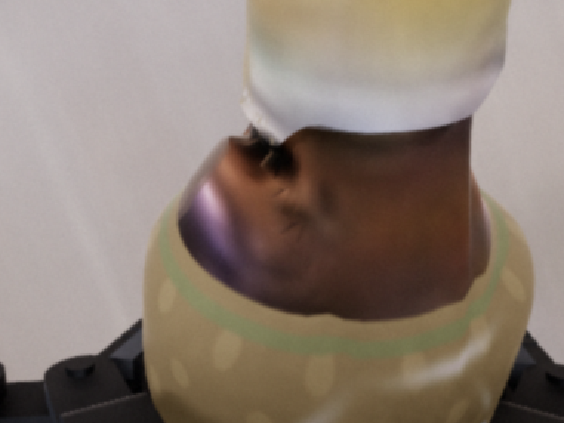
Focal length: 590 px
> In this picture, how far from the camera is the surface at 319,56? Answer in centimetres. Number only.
6.3
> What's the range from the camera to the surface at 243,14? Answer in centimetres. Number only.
25.4
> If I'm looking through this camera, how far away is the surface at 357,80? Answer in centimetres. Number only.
6.4
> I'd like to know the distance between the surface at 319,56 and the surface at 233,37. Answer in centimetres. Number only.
20.2
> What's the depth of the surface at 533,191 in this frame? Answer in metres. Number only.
0.259
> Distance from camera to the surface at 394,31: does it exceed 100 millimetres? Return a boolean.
false
